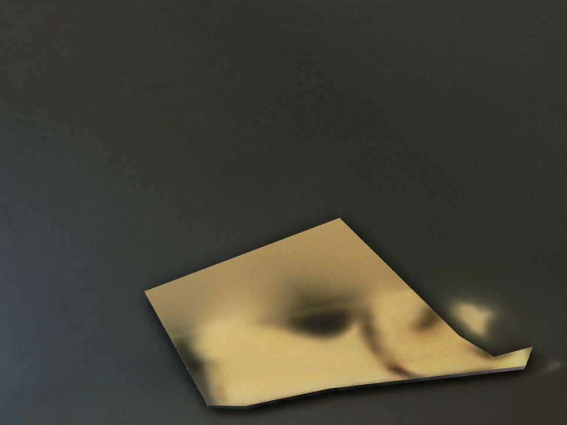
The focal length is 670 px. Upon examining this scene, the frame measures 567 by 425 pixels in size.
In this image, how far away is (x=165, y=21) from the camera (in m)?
0.37

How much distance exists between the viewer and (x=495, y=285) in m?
0.26

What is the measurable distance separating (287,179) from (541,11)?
0.17m

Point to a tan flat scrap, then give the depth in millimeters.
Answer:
[305,322], 248 millimeters

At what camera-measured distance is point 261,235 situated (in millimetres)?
277

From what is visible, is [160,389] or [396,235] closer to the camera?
[160,389]

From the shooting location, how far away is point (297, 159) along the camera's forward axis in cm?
30.1

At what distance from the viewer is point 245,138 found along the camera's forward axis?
0.31 metres

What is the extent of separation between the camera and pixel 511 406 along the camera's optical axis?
22.6cm

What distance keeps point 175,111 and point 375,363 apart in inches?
6.28

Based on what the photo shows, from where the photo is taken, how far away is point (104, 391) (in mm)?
241

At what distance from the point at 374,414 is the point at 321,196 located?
0.10 metres

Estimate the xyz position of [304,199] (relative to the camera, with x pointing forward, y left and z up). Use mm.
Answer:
(287, -9, 5)

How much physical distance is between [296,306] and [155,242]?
0.07 meters

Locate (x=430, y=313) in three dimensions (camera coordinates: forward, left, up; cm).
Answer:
(24.6, -5.4, -3.8)

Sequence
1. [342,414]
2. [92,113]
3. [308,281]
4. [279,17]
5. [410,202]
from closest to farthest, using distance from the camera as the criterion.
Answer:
[342,414] → [308,281] → [410,202] → [92,113] → [279,17]

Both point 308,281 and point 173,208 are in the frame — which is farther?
point 173,208

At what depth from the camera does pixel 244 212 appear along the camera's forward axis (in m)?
0.28
